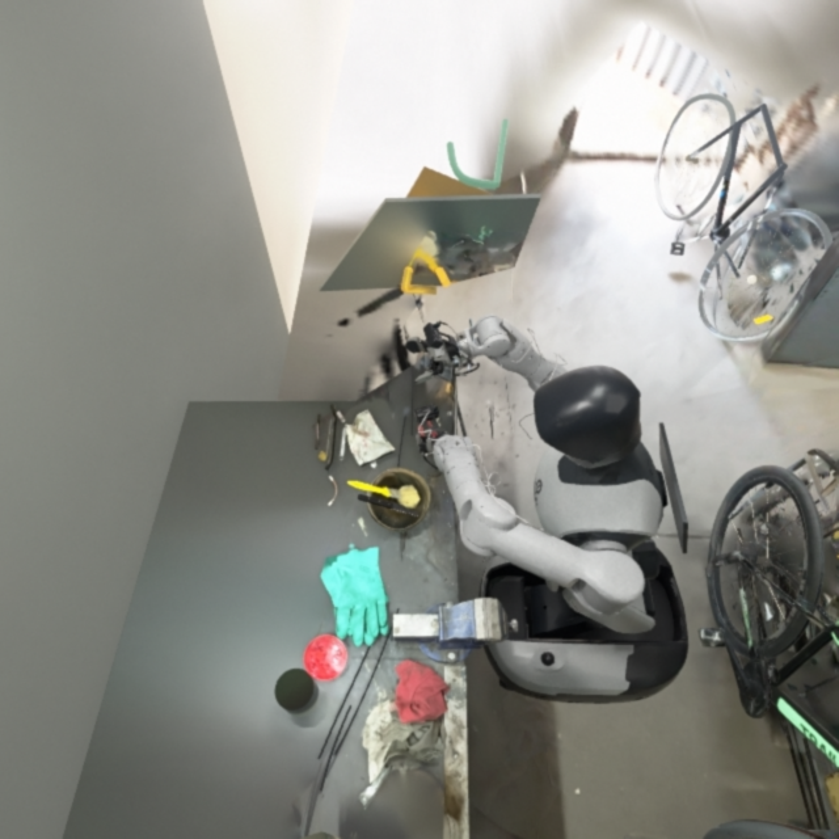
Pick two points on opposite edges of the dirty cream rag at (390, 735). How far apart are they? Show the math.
Real size: about 17.6 cm
Endpoints: (363, 744), (436, 722)
Size in pixels = sqrt((436 - 363)^2 + (744 - 722)^2) = 76 px
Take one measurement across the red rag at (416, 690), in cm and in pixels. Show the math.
Real size: about 12.1 cm
Endpoints: (395, 692), (445, 689)
Size in pixels = sqrt((445 - 395)^2 + (692 - 689)^2) = 50 px
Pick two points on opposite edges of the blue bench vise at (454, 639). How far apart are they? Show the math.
Real size: about 14.7 cm
Endpoints: (450, 601), (457, 661)
Size in pixels = sqrt((457 - 450)^2 + (661 - 601)^2) = 60 px
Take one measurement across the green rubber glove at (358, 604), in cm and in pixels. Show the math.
Real size: about 25.8 cm
Endpoints: (346, 552), (369, 646)
Size in pixels = sqrt((369 - 346)^2 + (646 - 552)^2) = 97 px
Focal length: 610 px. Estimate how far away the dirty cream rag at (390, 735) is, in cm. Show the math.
Distance = focal length * real size / size in pixels = 610 * 17.6 / 76 = 141.3 cm
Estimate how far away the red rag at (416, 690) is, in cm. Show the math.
Distance = focal length * real size / size in pixels = 610 * 12.1 / 50 = 147.6 cm
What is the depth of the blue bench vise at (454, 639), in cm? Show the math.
Distance = focal length * real size / size in pixels = 610 * 14.7 / 60 = 149.4 cm
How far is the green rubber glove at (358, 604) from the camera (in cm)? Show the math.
Distance = focal length * real size / size in pixels = 610 * 25.8 / 97 = 162.2 cm
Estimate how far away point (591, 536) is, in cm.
134.3
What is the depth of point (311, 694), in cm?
139.2
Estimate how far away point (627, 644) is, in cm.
211.3
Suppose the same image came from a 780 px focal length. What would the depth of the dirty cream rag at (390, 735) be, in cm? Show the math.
Distance = focal length * real size / size in pixels = 780 * 17.6 / 76 = 180.6 cm
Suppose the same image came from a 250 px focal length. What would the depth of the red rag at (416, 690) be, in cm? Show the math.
Distance = focal length * real size / size in pixels = 250 * 12.1 / 50 = 60.5 cm
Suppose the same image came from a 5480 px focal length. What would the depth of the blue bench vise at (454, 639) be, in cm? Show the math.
Distance = focal length * real size / size in pixels = 5480 * 14.7 / 60 = 1342.6 cm
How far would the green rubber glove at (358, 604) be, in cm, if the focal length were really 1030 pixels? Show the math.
Distance = focal length * real size / size in pixels = 1030 * 25.8 / 97 = 274.0 cm
